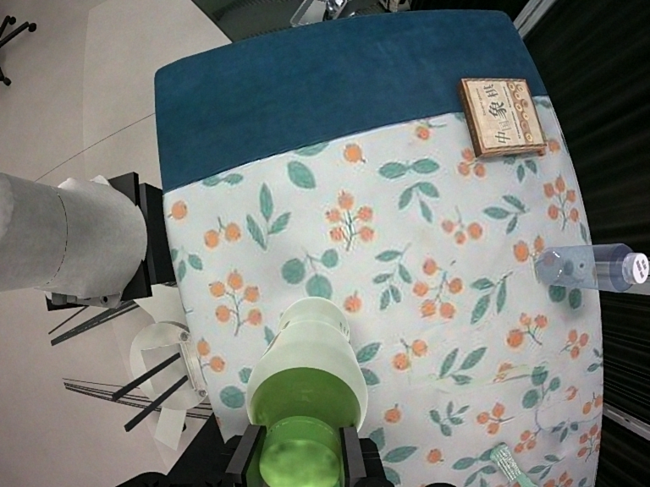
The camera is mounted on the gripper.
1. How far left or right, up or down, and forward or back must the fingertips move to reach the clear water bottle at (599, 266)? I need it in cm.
Right by 30.0 cm; up by 6.3 cm; forward by 15.8 cm.
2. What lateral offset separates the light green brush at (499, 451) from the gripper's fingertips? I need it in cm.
Right by 26.8 cm.
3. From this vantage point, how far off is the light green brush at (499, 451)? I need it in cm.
Roughly 38.8 cm.
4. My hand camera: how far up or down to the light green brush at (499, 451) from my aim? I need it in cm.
Down by 21.6 cm.
